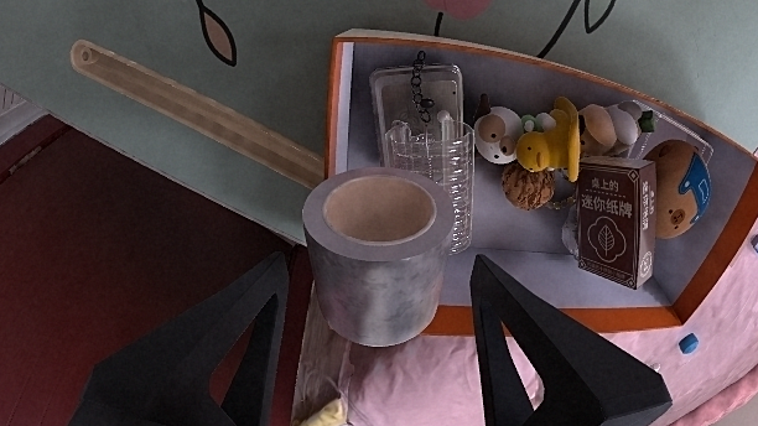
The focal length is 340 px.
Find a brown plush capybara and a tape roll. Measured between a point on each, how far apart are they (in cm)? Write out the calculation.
Brown plush capybara: pixel (680, 172), depth ≈ 12.0 cm
Tape roll: pixel (361, 230), depth ≈ 12.7 cm
Offset in the image plane ≈ 15.5 cm
Depth offset = 12.7 - 12.0 = 0.7 cm
Straight-line distance = √(offset in the image plane² + depth offset²) = √(15.5² + 0.7²) = 15.5 cm
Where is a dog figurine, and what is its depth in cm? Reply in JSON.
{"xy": [512, 133], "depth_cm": 14.5}
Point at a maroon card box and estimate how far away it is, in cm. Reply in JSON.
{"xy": [612, 186], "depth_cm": 13.6}
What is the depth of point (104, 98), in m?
0.15
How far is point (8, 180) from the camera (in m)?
0.37
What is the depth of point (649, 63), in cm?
13.6
